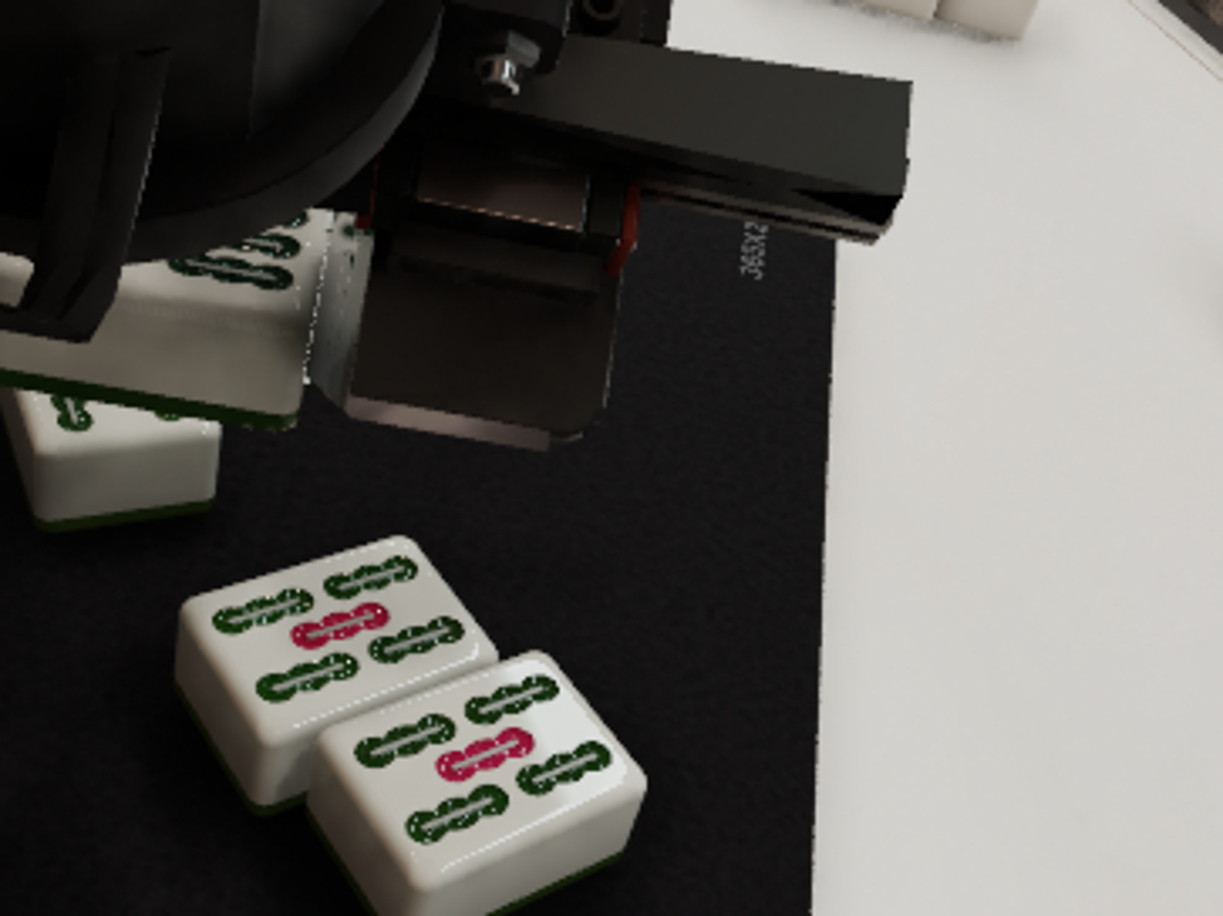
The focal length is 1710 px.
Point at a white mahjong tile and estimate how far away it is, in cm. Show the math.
Position in the image: (446, 766)
Endpoints: (333, 860), (609, 729)
Span in the image = √((609 - 333)² + (860 - 729)²) = 306 px
Physical span ≈ 4.8 cm
Depth = focal length × physical span / span in the image = 1710 × 4.8 / 306 = 26.8 cm
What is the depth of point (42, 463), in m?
0.30
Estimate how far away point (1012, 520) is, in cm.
39.1
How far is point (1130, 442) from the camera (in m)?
0.43
